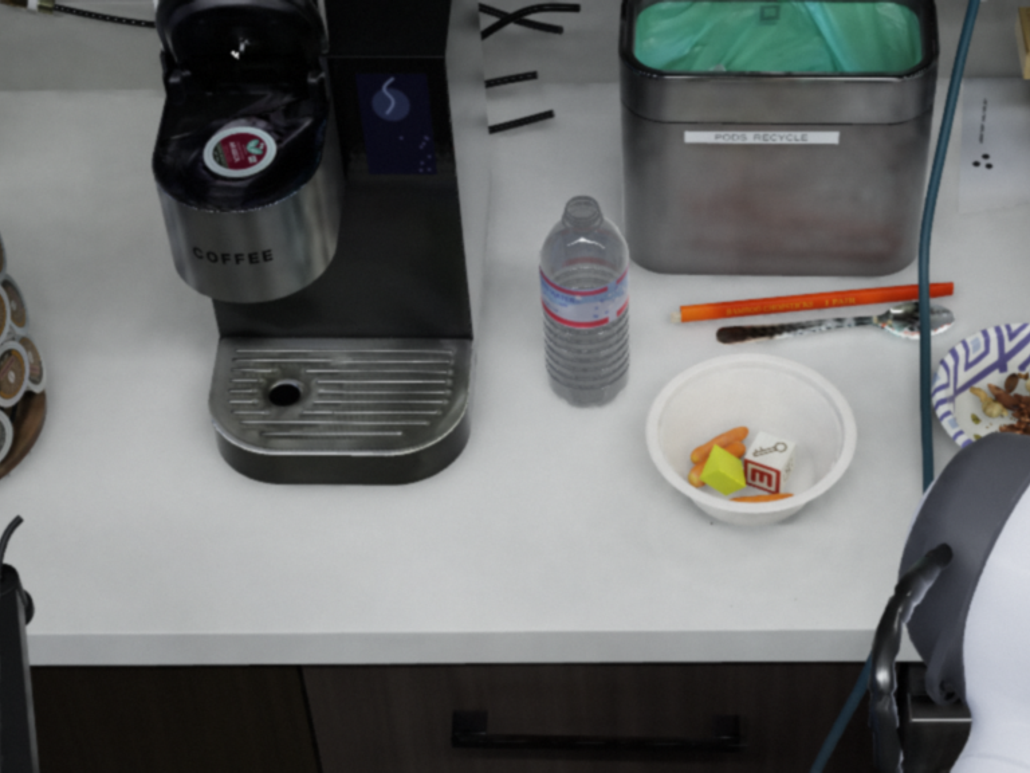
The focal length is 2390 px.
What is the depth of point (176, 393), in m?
1.901
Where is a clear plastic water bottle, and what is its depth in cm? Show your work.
Pixel: (582, 256)
Edge pixels: (542, 310), (628, 309)
Size in the image = √((628 − 542)² + (310 − 309)²) = 86 px
Actual size ≈ 6.6 cm
Depth = focal length × actual size ÷ size in the image = 2390 × 6.6 ÷ 86 = 183.4 cm
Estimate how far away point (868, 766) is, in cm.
187.2
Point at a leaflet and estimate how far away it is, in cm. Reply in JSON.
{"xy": [1009, 129], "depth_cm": 206.8}
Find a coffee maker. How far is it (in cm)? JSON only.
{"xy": [293, 232], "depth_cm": 164.5}
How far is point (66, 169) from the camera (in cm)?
208.2
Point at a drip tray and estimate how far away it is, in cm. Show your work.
Pixel: (254, 399)
Edge pixels: (209, 410), (471, 412)
Size in the image = √((471 − 209)² + (412 − 410)²) = 262 px
Actual size ≈ 20.2 cm
Depth = focal length × actual size ÷ size in the image = 2390 × 20.2 ÷ 262 = 184.3 cm
